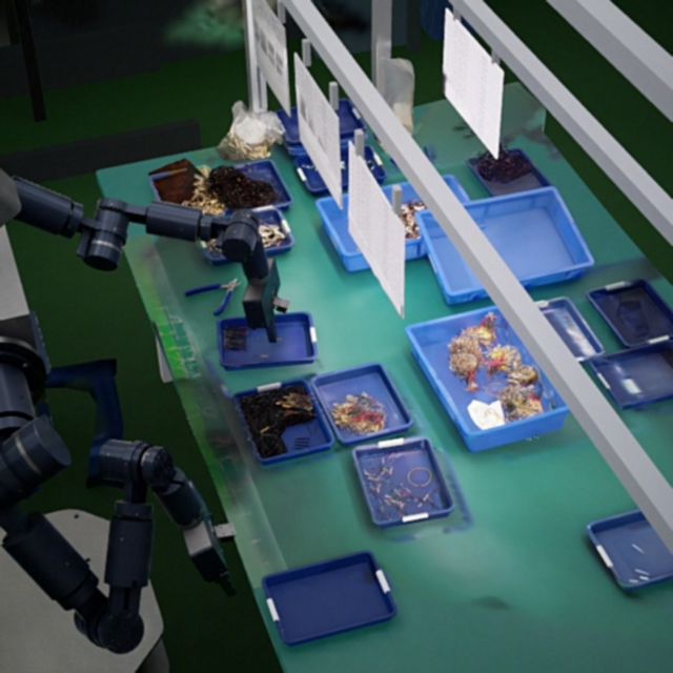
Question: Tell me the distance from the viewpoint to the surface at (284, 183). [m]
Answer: Around 3.59 m.

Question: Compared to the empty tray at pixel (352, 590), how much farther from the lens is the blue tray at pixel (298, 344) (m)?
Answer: Around 0.55 m.

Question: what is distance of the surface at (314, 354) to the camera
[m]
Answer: Around 3.07 m.

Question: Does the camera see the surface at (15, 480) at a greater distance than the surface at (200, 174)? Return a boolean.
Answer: False

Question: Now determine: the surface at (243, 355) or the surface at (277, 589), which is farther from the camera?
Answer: The surface at (243, 355).

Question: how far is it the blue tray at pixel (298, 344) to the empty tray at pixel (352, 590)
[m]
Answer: Around 0.72 m.

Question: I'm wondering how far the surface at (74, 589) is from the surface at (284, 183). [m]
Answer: Around 1.59 m.

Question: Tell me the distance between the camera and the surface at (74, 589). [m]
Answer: Around 2.24 m.

